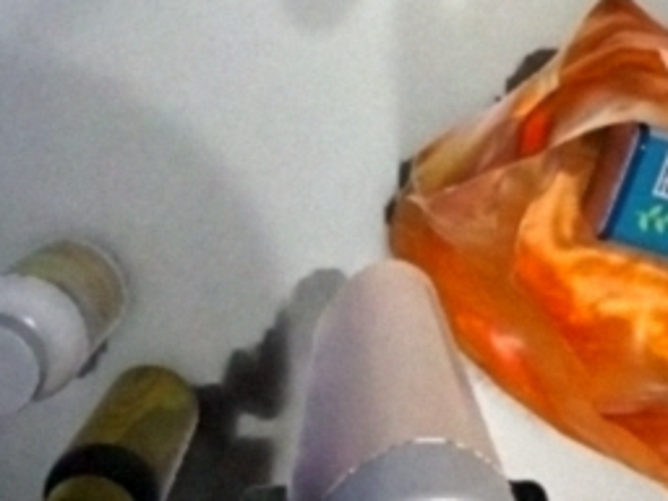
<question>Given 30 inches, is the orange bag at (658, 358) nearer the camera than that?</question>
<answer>Yes</answer>
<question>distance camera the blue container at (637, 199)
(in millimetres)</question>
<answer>325 millimetres</answer>
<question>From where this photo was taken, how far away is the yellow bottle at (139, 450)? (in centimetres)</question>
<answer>33.2 centimetres</answer>
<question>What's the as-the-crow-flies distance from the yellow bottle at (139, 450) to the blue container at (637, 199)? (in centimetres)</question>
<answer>24.3 centimetres</answer>
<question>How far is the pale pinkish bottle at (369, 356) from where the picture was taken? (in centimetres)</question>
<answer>14.4 centimetres</answer>
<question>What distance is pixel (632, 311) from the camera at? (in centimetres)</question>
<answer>38.4 centimetres</answer>
